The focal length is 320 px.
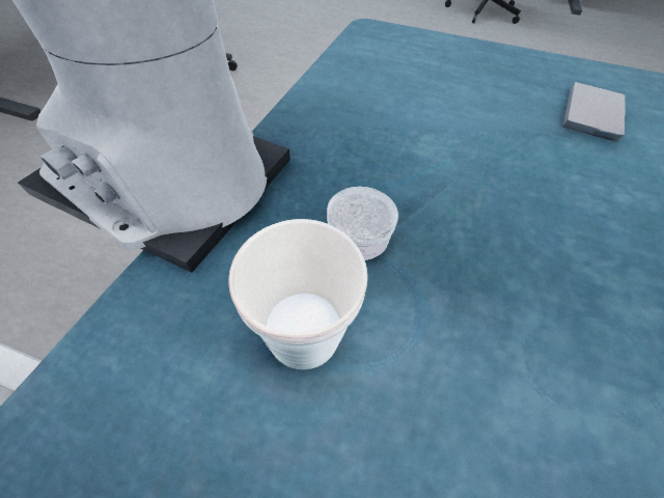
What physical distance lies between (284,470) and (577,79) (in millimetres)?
669

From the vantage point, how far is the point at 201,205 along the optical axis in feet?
0.90

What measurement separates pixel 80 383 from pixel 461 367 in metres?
0.27

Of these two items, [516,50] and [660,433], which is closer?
[660,433]

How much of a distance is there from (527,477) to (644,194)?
348 millimetres

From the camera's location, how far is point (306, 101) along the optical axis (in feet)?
1.46

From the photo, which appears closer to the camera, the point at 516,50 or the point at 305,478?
the point at 305,478

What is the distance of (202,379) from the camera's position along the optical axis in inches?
9.05

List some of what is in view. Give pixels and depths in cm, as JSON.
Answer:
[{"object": "flat box", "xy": [588, 115], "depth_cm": 43.4}]

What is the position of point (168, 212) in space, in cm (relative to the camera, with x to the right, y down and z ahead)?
(-13.5, -3.1, 26.8)

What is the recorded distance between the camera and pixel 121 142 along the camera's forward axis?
0.22 metres

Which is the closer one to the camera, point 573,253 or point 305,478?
point 305,478

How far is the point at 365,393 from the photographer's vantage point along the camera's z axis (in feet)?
0.75

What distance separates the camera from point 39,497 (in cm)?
18.8

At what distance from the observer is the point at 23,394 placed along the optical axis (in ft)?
0.72

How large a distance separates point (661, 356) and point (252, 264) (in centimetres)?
32.3

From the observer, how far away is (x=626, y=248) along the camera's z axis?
317 mm

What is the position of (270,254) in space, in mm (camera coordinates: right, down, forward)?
(-39, 4, 206)
